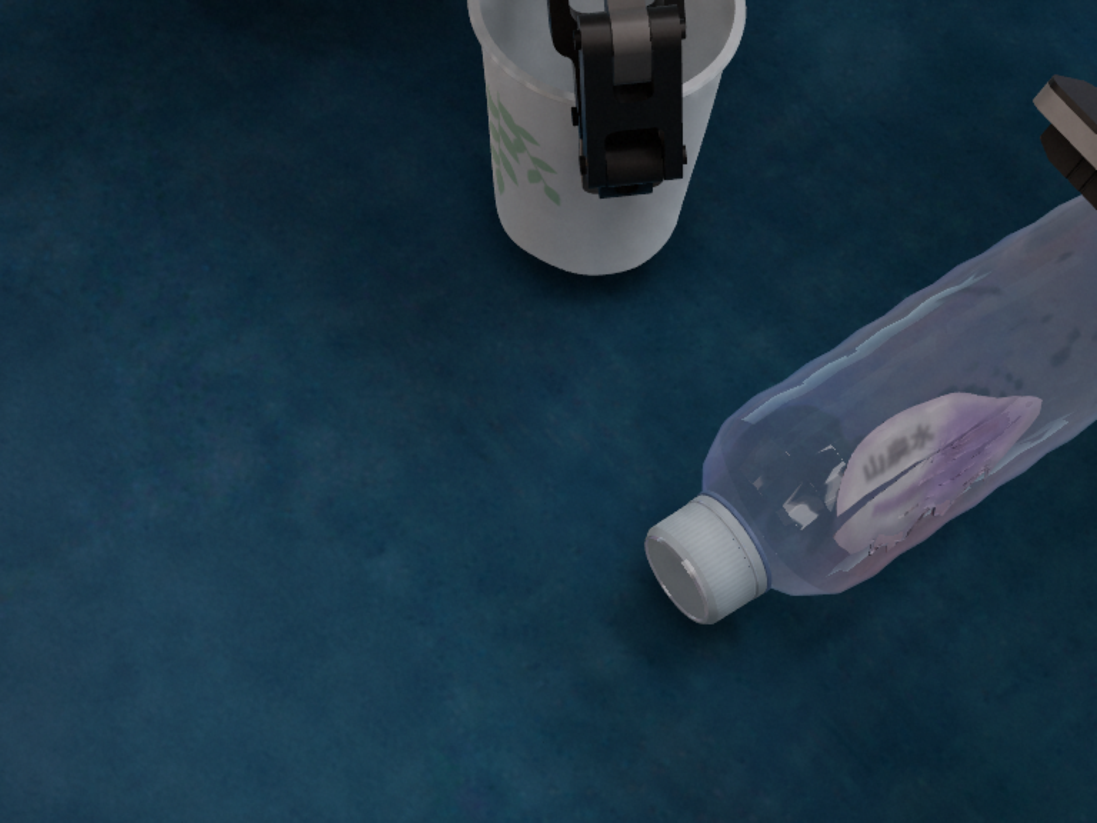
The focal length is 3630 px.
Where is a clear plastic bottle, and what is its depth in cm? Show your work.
Position in the image: (960, 410)
Endpoints: (875, 320), (988, 494)
Size in the image = sqrt((988 - 875)^2 + (494 - 320)^2) = 207 px
True size: about 5.5 cm
Distance from the camera = focal length * true size / size in the image = 3630 * 5.5 / 207 = 96.4 cm
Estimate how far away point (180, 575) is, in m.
0.988
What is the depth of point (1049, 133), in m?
0.751
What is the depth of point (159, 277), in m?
1.040
